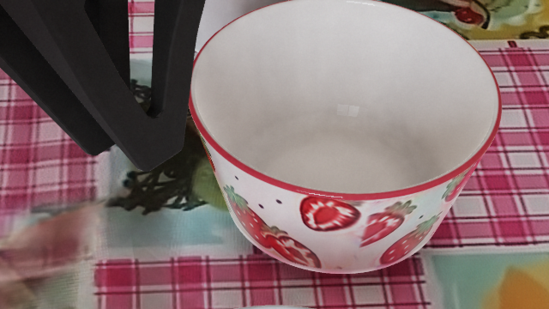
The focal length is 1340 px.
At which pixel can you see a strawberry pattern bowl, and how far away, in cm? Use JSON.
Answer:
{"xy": [351, 145], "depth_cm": 54.6}

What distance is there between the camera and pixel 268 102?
0.539 meters

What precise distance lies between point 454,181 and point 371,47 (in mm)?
94

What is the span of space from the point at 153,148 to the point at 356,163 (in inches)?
7.45

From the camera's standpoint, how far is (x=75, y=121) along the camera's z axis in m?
0.375

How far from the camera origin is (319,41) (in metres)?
0.536

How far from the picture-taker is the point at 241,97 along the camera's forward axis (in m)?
0.527

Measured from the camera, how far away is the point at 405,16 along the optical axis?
52.5cm

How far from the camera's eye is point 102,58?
33.5 cm

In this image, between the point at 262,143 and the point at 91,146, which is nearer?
the point at 91,146

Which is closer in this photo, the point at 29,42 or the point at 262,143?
the point at 29,42

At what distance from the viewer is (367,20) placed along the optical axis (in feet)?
1.742

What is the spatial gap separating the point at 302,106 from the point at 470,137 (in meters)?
0.078

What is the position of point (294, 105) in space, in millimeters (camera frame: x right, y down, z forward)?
(8, -20, 545)

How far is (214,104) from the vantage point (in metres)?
0.509

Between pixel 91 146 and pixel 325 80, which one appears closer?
pixel 91 146

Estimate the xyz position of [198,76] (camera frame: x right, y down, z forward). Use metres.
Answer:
(-0.028, -0.029, 0.494)

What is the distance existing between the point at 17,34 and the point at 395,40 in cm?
20.8
